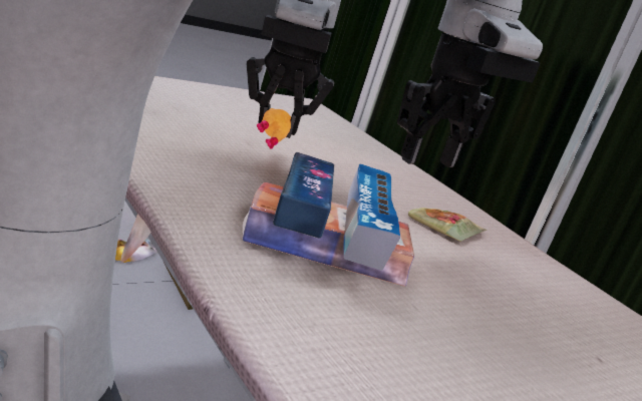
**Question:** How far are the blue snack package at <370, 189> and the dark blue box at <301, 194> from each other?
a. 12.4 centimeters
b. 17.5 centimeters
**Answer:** a

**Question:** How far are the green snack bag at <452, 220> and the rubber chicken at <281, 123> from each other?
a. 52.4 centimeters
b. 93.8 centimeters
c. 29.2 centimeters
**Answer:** c

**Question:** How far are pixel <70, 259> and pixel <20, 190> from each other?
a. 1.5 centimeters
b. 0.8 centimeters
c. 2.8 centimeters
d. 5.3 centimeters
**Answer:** d

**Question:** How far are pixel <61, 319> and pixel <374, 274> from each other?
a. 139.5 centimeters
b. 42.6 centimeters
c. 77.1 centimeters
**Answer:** b

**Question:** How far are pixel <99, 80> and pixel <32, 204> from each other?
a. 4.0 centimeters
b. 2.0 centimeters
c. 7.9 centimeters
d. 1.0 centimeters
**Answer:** c

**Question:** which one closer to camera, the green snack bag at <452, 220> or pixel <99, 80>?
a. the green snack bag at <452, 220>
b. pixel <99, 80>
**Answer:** b

